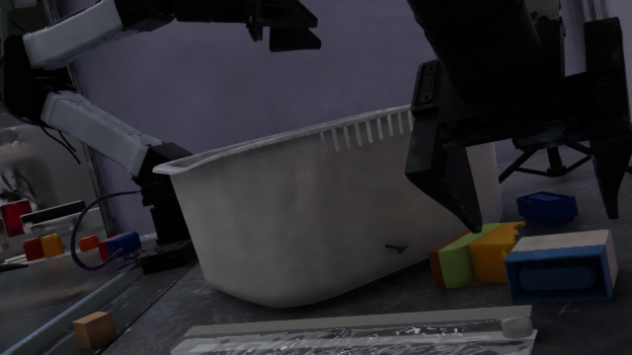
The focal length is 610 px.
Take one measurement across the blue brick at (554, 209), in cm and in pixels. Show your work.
Physical size ≈ 6.8 cm
Edge pixels: (517, 203), (578, 213)
Apparent size = √((578 - 517)² + (213 - 203)²) = 62 px
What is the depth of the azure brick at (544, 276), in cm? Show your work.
Physical size ≈ 6.6 cm
Edge pixels: (507, 280), (610, 271)
Apparent size = √((610 - 507)² + (280 - 271)²) = 103 px
Depth = focal length × physical size / apparent size = 610 × 6.6 / 103 = 39.1 cm
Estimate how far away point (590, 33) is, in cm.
38.8
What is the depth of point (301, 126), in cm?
123.0
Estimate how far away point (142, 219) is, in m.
1.288
